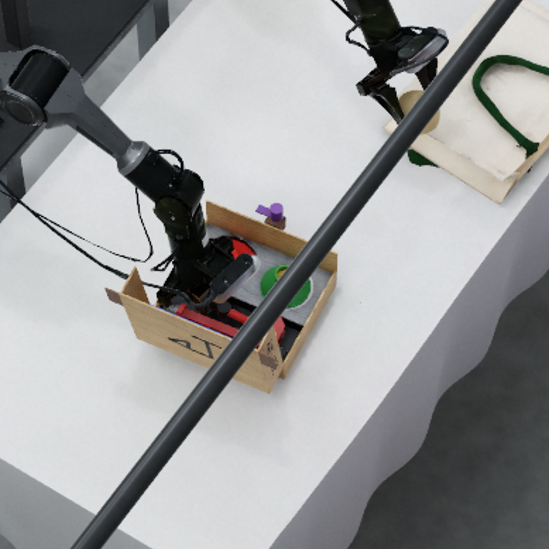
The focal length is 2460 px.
I'm wondering how far the spot at column 456, row 131 is from the spot at column 515, row 463. Answer in m. Use a full sentence.
Answer:
The distance from the spot at column 515, row 463 to the spot at column 456, row 131 is 0.84 m.
I want to know how far the spot at column 10, row 153 is from the camera. Answer in m. Use a full sentence.
Answer:
Relative to the camera, the spot at column 10, row 153 sits at a depth of 3.77 m.
Tell me the distance from the viewpoint to the spot at column 466, row 538. Answer in m. Use a full sentence.
Answer:
In camera coordinates, the spot at column 466, row 538 has a depth of 4.33 m.
How far is the spot at column 64, row 91 from me, looking through this camera, in m? Use a full sentence.
Answer:
From the lens, the spot at column 64, row 91 is about 3.39 m away.
What's the z-distance of the spot at column 27, row 123 from the camera, in m? Use a full sentence.
Answer:
From the viewpoint of this photo, the spot at column 27, row 123 is 3.41 m away.
Kindly provide the distance between the spot at column 27, row 123 and the spot at column 325, row 243. Answer in m. Use a full sentence.
Answer:
Going straight from the spot at column 27, row 123 to the spot at column 325, row 243 covers 1.01 m.
whats closer to the camera the spot at column 515, row 463 or the spot at column 325, row 243
Use a full sentence.
Answer:
Between the spot at column 515, row 463 and the spot at column 325, row 243, the one closer to the camera is the spot at column 325, row 243.
For this image, determine the depth of the spot at column 456, row 131. Answer in m. Use a full sentence.
Answer:
The spot at column 456, row 131 appears at a camera distance of 3.80 m.
